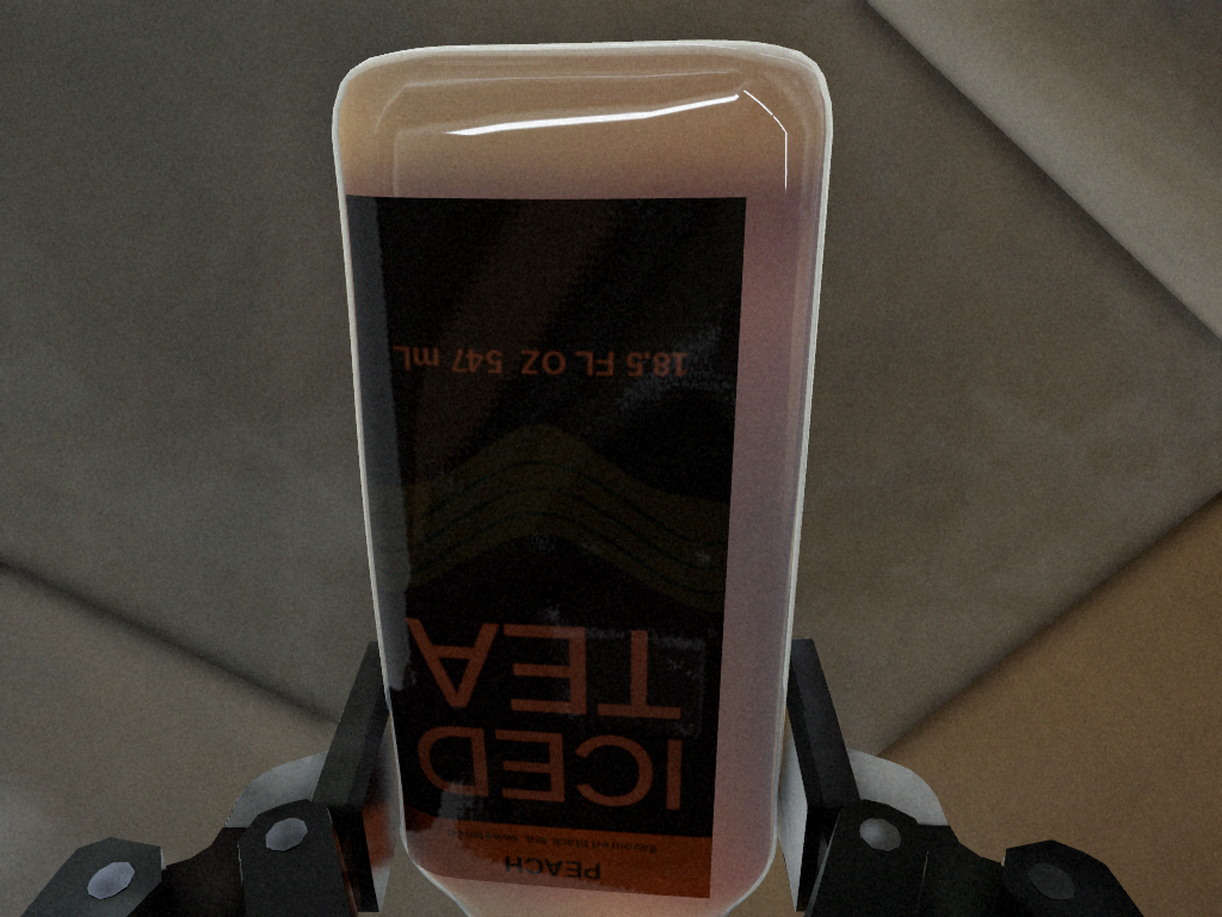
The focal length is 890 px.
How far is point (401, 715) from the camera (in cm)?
13.1
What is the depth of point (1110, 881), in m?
0.106
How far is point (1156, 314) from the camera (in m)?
0.205
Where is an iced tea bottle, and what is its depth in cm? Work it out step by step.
Position in the image: (536, 720)
Edge pixels: (360, 478), (805, 478)
Span in the image = 805 - 360 = 445 px
Physical span ~ 5.9 cm
Depth = focal length * physical span / span in the image = 890 * 5.9 / 445 = 11.8 cm
